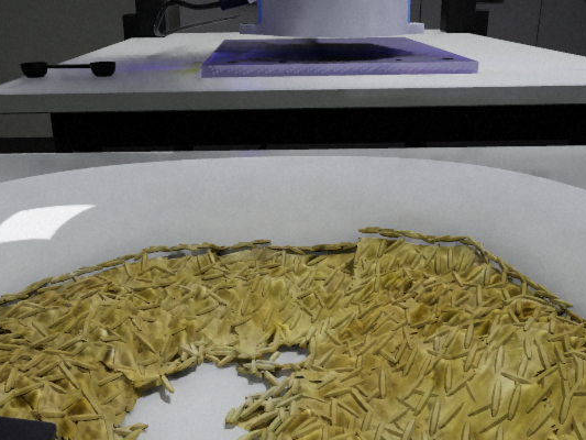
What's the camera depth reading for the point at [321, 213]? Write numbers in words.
twenty centimetres

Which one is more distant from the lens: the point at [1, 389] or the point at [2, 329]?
the point at [2, 329]

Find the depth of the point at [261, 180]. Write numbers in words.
twenty-one centimetres

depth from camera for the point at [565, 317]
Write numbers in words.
fifteen centimetres

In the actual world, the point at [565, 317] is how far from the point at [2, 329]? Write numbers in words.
fourteen centimetres

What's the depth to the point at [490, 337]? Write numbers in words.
fifteen centimetres

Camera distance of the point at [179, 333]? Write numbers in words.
seventeen centimetres

